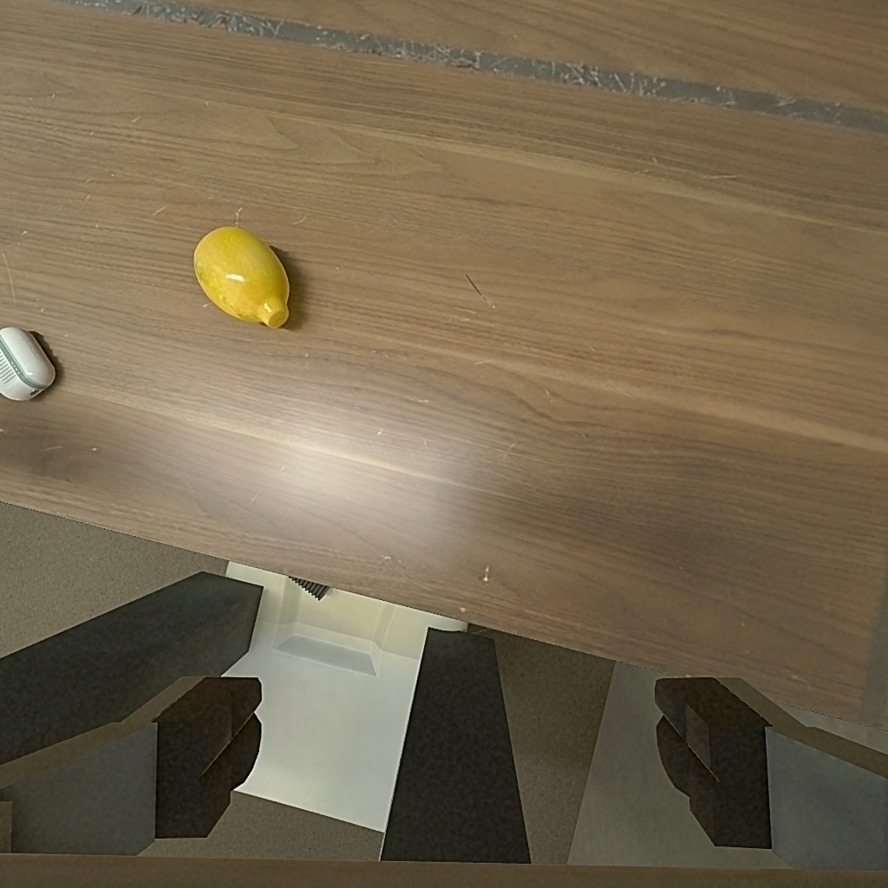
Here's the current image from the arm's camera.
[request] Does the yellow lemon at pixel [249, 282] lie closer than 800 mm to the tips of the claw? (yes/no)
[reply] Yes
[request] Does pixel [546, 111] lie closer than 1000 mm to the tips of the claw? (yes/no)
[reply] Yes
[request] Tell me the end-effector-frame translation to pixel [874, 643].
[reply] Right: 330 mm, down: 91 mm and forward: 255 mm
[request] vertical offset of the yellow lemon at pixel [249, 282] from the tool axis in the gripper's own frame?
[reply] Up: 185 mm
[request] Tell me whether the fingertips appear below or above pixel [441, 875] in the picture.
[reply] Above
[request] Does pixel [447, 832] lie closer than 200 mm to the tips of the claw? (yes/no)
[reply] No
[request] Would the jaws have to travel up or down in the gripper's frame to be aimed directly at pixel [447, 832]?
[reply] Down
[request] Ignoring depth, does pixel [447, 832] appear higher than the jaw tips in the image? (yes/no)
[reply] No
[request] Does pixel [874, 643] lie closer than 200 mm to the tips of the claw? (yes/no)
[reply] No
